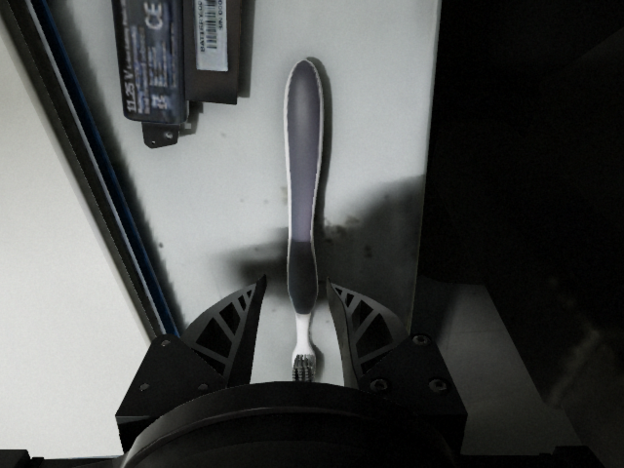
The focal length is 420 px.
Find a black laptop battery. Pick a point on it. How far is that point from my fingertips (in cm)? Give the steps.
Where the fingertips would meet: at (301, 273), depth ≈ 18.7 cm
Black laptop battery: at (155, 34), depth ≈ 14.0 cm
Ahead = object depth − fingertip depth = 14.0 − 18.7 = -4.7 cm
Right of the fingertips ≈ -4.7 cm
Down from the fingertips ≈ -8.3 cm
Distance = √(ahead² + right² + down²) = √((-4.7)² + (-4.7)² + (-8.3)²) = 10.6 cm
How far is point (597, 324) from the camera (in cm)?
35.2
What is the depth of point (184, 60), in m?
0.15
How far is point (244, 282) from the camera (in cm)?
22.7
